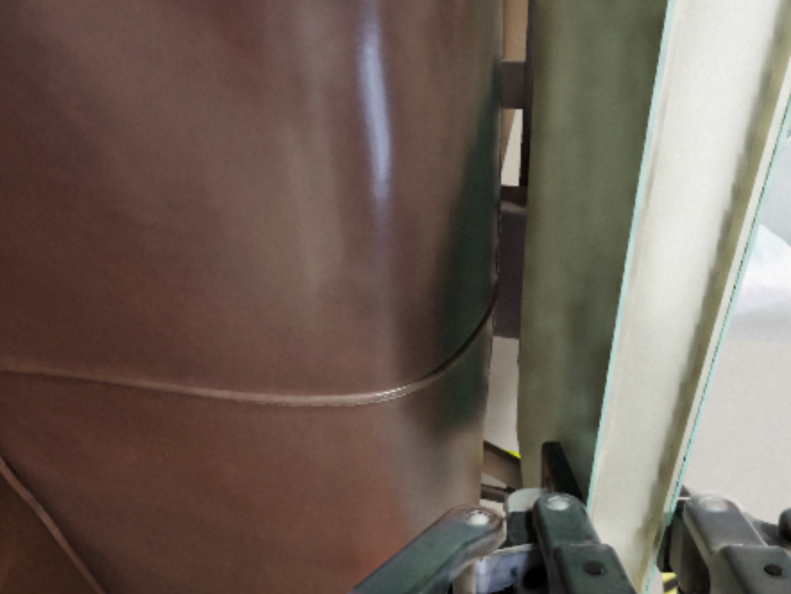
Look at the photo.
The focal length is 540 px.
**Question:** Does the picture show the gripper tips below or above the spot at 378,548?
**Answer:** above

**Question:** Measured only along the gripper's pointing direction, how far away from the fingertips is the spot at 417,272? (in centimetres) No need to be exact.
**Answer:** 3 cm

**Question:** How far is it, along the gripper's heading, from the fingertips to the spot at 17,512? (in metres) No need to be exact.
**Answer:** 0.08 m

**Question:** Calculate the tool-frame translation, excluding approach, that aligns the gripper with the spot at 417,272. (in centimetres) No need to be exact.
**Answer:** left: 6 cm, up: 6 cm

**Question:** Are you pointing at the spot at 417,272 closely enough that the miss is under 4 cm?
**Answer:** nope

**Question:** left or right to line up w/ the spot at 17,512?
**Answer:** left

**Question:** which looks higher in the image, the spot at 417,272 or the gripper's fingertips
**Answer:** the spot at 417,272

